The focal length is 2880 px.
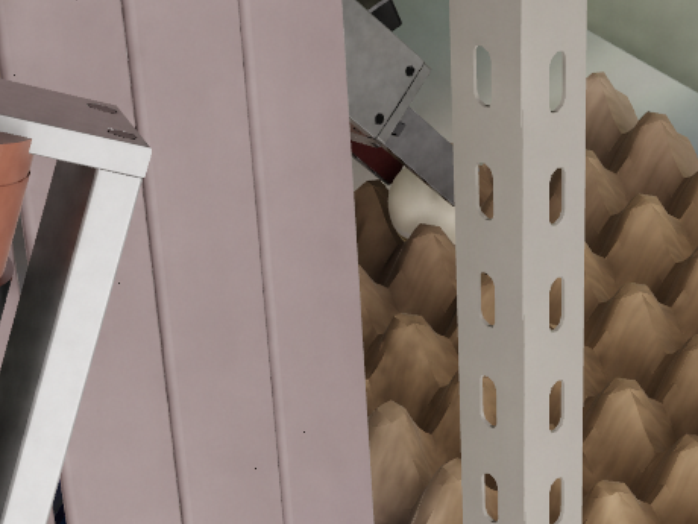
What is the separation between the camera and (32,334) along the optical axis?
63.2cm

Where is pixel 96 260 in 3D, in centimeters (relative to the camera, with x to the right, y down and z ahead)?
(-5.4, 0.0, 61.4)

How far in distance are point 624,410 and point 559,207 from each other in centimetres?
17.3

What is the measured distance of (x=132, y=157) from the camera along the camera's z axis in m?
0.61

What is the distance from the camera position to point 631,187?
1.48 m

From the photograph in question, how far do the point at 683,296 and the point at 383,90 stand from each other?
0.632 ft

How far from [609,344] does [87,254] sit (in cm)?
78.5

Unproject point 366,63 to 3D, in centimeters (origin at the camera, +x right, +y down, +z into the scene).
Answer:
(0.8, -9.0, 130.9)

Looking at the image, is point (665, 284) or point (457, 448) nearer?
point (457, 448)

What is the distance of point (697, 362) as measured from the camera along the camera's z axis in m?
1.34

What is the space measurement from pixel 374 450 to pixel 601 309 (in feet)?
0.51

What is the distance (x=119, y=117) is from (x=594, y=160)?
844 mm

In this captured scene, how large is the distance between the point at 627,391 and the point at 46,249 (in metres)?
0.71

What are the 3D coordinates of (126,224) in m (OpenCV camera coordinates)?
(-0.047, -0.008, 0.614)

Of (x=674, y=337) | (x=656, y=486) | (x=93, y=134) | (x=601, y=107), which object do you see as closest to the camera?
(x=93, y=134)

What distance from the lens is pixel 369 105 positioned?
1315mm

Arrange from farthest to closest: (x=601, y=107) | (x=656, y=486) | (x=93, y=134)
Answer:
1. (x=601, y=107)
2. (x=656, y=486)
3. (x=93, y=134)

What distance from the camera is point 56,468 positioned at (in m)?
0.62

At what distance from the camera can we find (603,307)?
1.40 metres

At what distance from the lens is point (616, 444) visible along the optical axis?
132.2 cm

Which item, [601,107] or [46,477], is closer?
[46,477]

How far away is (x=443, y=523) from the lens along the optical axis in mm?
1278

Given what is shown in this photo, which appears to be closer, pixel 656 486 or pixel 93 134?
pixel 93 134
